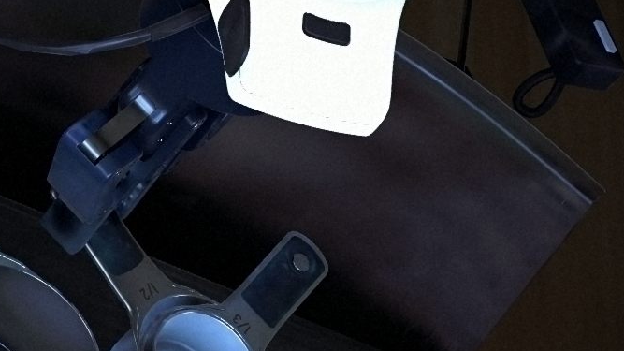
**Question:** Find the depth of the spot at (590, 343).
**Answer:** Approximately 320 cm.

**Question:** what depth is the spot at (118, 84) at
**Answer:** Approximately 181 cm.

**Question:** Is it the case that the spot at (134, 150) is closer to the camera than the spot at (413, 227)? (Y/N)
**Answer:** Y.

